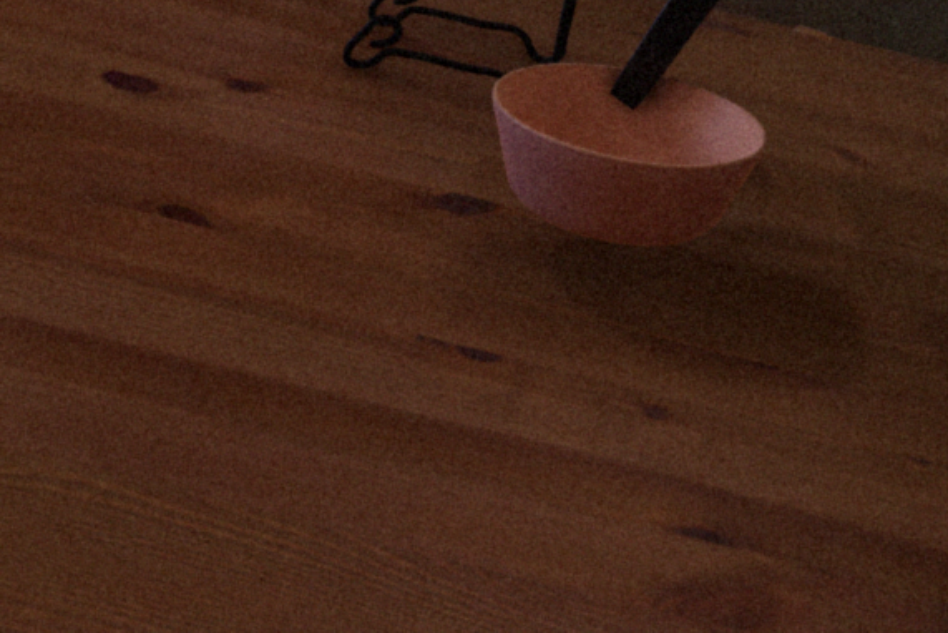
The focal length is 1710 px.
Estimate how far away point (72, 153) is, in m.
0.81
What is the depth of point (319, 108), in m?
0.91
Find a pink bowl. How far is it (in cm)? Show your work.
Position in the image: (674, 145)
Opposite edges: (498, 130), (743, 181)
Size in the image = √((743 − 498)² + (181 − 130)²) = 250 px
Physical size ≈ 11.2 cm
Depth = focal length × physical size ÷ size in the image = 1710 × 11.2 ÷ 250 = 76.6 cm
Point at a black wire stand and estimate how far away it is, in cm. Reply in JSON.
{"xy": [568, 5], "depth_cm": 94.0}
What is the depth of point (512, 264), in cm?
80.2
